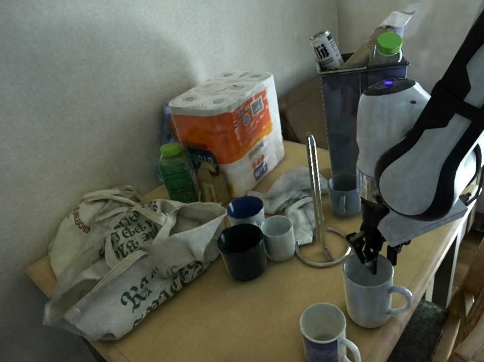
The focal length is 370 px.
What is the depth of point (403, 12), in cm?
97.1
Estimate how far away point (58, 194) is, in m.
1.034
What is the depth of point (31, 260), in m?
1.021
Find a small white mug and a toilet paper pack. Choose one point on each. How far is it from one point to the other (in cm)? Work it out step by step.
Small white mug: at (278, 242), depth: about 84.2 cm
Toilet paper pack: at (222, 124), depth: about 100.9 cm
Gap across the image: about 32.9 cm
Depth gap = 100.9 - 84.2 = 16.7 cm
Distance = sqrt(gap across the image^2 + depth gap^2) = sqrt(32.9^2 + 16.7^2) = 36.9 cm
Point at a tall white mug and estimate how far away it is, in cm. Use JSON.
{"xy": [376, 289], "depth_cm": 63.1}
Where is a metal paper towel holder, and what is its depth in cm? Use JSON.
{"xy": [309, 153], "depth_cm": 77.5}
